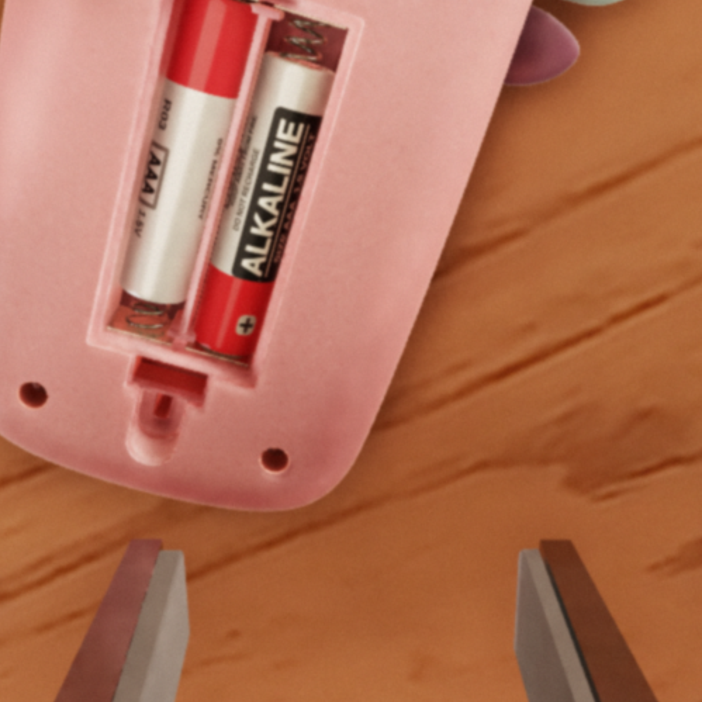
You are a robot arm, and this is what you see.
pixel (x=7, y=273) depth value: 12.1 centimeters
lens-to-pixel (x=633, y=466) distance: 16.2 centimeters
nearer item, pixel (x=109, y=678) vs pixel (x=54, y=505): Pixel (x=109, y=678)
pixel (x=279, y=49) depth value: 12.2 centimeters
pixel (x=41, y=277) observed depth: 12.1 centimeters
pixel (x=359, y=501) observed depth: 16.4 centimeters
